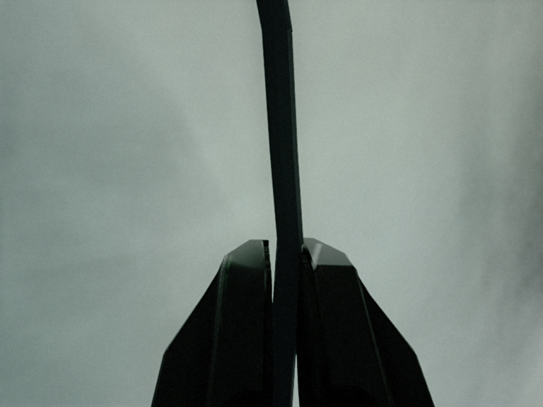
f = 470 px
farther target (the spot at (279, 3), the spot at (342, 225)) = spot at (342, 225)
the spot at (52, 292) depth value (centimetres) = 10.6
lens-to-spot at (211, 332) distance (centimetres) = 7.3
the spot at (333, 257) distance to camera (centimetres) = 8.6
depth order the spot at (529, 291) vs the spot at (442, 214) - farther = spot at (529, 291)
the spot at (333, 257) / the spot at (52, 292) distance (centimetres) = 6.5
